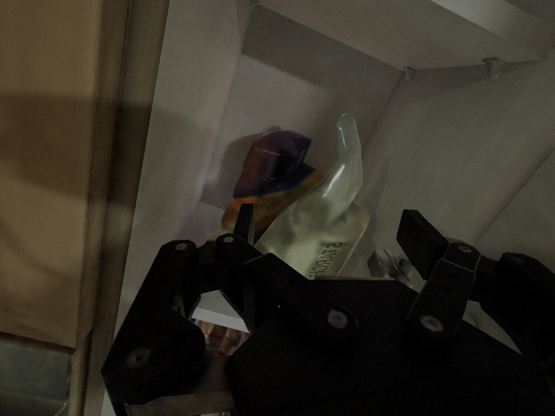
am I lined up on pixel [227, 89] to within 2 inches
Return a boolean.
false

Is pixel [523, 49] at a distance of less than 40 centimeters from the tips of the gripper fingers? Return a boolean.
true

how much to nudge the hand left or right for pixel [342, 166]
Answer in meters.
right by 0.030 meters

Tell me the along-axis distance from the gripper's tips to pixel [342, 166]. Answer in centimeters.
~8.5 centimeters

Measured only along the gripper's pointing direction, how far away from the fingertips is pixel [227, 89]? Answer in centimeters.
~24.6 centimeters

